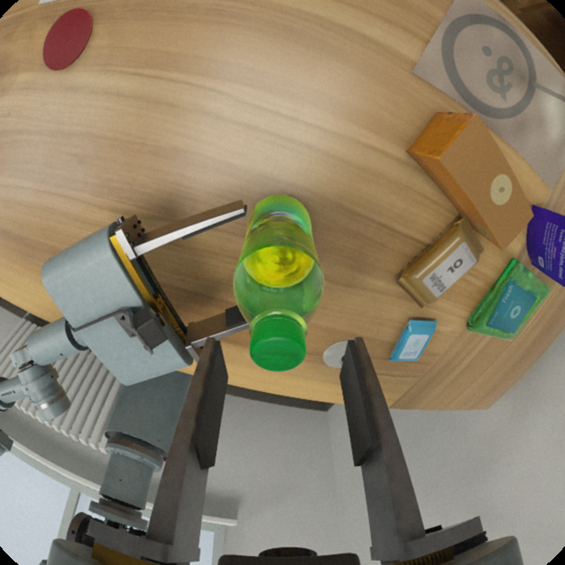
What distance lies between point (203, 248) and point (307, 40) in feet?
0.877

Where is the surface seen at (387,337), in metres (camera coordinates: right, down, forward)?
(0.170, 0.089, 0.403)

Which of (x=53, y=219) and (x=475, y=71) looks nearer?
(x=475, y=71)

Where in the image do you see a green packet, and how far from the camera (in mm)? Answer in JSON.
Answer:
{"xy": [482, 312], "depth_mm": 355}

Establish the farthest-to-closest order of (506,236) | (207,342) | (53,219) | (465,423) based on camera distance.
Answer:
1. (465,423)
2. (53,219)
3. (506,236)
4. (207,342)

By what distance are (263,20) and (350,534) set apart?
1.804 metres

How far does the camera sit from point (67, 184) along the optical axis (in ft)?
0.843

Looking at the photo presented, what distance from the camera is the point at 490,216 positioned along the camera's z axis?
0.210m

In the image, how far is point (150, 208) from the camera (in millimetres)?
285

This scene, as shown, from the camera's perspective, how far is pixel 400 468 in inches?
2.57

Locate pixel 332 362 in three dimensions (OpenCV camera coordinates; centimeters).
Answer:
(8.4, 13.4, 43.0)

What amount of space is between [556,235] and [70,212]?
695 millimetres

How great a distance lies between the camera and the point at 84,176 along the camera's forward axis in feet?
0.835

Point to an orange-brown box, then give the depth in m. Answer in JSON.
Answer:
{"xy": [442, 146], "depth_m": 0.186}

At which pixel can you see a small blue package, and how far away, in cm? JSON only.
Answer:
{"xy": [424, 331], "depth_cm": 37.2}

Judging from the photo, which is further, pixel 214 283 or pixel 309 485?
pixel 309 485

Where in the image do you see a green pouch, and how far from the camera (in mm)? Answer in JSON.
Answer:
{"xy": [512, 313], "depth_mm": 343}

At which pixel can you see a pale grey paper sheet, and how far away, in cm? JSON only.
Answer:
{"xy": [460, 64], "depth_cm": 18.1}

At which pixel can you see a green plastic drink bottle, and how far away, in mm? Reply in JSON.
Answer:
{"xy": [274, 231], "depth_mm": 185}

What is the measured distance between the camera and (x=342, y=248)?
318 millimetres

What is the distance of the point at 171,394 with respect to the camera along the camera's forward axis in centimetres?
54.1

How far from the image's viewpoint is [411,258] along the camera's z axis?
1.064ft

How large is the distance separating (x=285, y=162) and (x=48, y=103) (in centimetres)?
33.0
